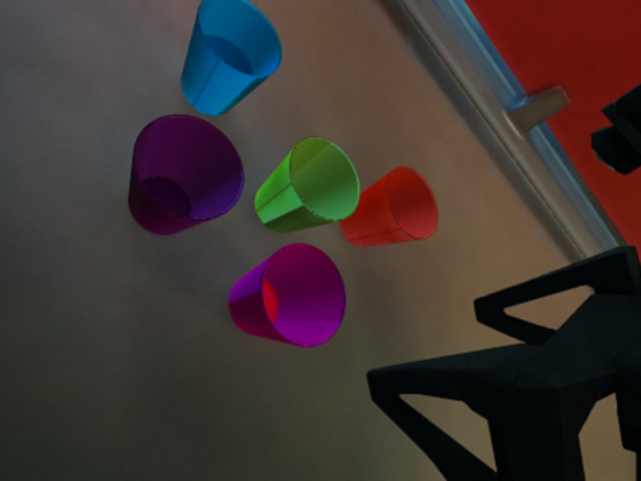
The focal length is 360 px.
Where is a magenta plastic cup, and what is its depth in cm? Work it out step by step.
Pixel: (306, 301)
Endpoints: (239, 279), (345, 306)
Span in pixels = √((345 - 239)² + (306 - 279)²) = 109 px
True span ≈ 8.8 cm
Distance from the camera = focal length × true span / span in pixels = 360 × 8.8 / 109 = 29.1 cm
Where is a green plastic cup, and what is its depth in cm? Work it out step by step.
Pixel: (325, 198)
Endpoints: (273, 230), (347, 156)
Span in pixels = √((347 - 273)² + (230 - 156)²) = 105 px
True span ≈ 9.7 cm
Distance from the camera = focal length × true span / span in pixels = 360 × 9.7 / 105 = 33.3 cm
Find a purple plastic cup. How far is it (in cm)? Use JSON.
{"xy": [179, 159], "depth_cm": 29.2}
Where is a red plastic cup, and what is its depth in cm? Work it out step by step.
Pixel: (405, 193)
Endpoints: (383, 176), (392, 243)
Span in pixels = √((392 - 383)² + (243 - 176)²) = 68 px
True span ≈ 6.8 cm
Distance from the camera = focal length × true span / span in pixels = 360 × 6.8 / 68 = 36.0 cm
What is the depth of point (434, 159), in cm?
55.1
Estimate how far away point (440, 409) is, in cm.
42.7
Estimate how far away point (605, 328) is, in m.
0.11
